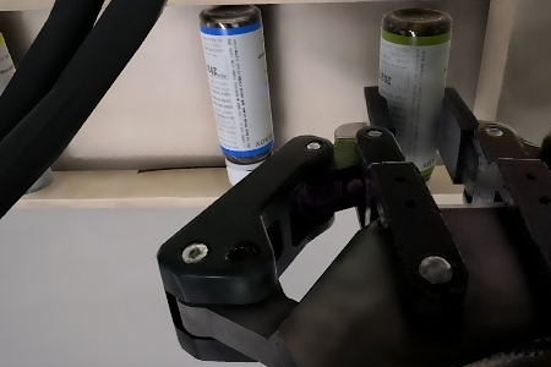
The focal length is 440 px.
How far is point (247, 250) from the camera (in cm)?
8.8
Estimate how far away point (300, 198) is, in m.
0.130
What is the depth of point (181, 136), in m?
0.211
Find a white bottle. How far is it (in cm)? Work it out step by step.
Location: (247, 124)
Endpoints: (210, 90), (268, 84)
Size in pixels = √((268 - 210)² + (90 - 84)²) = 58 px
Actual size ≈ 2.3 cm
Depth = focal length · actual size / size in pixels = 440 · 2.3 / 58 = 17.4 cm
